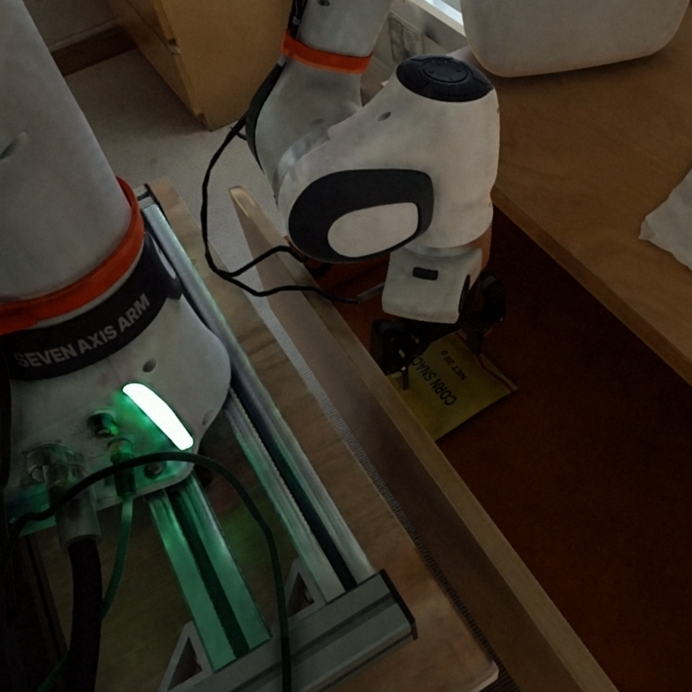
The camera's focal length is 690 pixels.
Guess how far pixel (7, 159) is from the lens. [cm] Return JSON. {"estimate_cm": 31.1}
Looking at this photo, would you say pixel (156, 22) is nearer to the camera than pixel (679, 219)? Return JSON. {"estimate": false}
With pixel (261, 657) as zero, what's the depth of pixel (633, 83)? [cm] Return JSON. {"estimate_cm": 29.7}
What's the straight distance from pixel (679, 219) over to pixel (633, 83)? [cm] Return JSON. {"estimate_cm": 20.6}
In this image, is pixel (562, 277) over 37 cm away from the camera? Return JSON. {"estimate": true}
